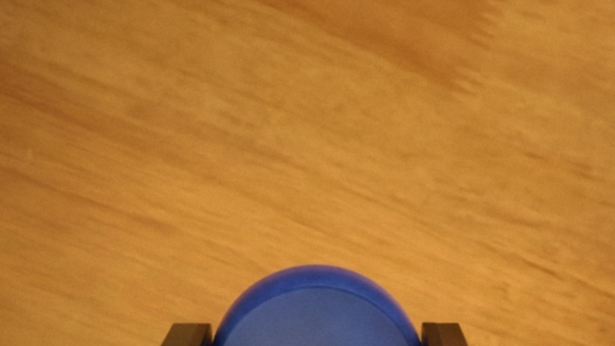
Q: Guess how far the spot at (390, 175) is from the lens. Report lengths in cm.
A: It's 23.5 centimetres away.
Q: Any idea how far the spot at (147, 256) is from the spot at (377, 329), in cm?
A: Straight line: 10.8 centimetres.
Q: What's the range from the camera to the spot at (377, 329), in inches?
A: Approximately 5.9 inches.
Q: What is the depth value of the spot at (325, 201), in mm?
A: 237 millimetres.
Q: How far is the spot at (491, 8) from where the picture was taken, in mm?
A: Depth: 227 millimetres.
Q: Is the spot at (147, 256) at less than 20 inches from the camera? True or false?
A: True.
